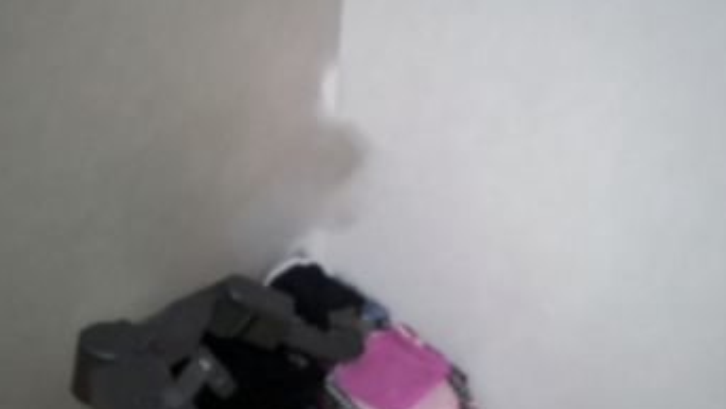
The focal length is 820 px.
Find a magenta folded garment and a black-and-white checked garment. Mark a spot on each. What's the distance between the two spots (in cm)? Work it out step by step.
Magenta folded garment: at (403, 365), depth ≈ 192.7 cm
Black-and-white checked garment: at (456, 376), depth ≈ 193.4 cm
Gap in the image plane ≈ 12.9 cm
Depth gap = 193.4 - 192.7 = 0.7 cm
Distance = √(gap in the image plane² + depth gap²) = √(12.9² + 0.7²) = 12.9 cm
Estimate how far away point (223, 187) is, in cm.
207.4
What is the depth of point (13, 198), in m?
1.769
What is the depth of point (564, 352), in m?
1.686
